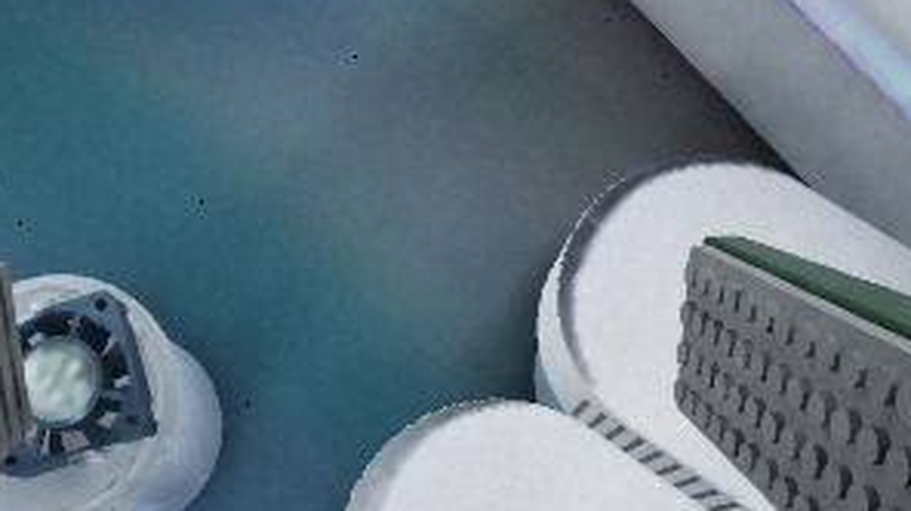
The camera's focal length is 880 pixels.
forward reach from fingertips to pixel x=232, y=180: 19 centimeters.
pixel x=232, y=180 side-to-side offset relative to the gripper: Left 4 centimeters.
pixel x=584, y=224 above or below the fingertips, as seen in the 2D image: Above.
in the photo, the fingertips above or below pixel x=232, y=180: Below.
